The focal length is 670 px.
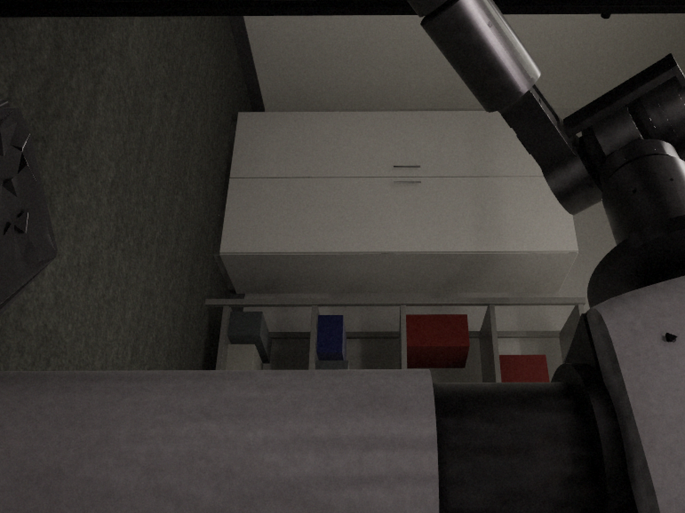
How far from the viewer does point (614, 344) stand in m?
0.449

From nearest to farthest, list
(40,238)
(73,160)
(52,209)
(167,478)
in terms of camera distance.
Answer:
(40,238)
(167,478)
(52,209)
(73,160)

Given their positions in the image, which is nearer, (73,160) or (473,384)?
(473,384)

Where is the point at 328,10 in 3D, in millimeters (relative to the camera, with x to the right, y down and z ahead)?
(-29, -519, 1423)

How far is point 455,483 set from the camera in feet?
1.390

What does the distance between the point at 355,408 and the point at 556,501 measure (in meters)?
0.140

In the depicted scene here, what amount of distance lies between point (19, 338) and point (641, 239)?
1470mm

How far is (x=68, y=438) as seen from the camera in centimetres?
44.2

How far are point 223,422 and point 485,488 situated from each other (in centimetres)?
17.4

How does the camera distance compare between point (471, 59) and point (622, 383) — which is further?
point (471, 59)

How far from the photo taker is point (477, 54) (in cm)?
68.6

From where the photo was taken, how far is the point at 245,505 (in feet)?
1.378

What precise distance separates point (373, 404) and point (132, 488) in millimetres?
159

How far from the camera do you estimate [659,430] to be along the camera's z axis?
15.85 inches

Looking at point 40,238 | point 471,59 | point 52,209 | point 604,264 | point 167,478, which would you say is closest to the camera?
point 40,238

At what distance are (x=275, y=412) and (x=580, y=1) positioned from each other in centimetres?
126.6

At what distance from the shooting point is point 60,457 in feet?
1.431

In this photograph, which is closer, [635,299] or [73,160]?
[635,299]

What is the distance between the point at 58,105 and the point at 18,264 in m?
1.896

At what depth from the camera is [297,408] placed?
17.65 inches

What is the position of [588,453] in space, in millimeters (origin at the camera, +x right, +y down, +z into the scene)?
(159, 128, 425)

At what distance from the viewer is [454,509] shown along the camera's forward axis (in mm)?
421

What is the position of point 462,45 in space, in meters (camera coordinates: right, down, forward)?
(0.123, -0.216, 0.685)
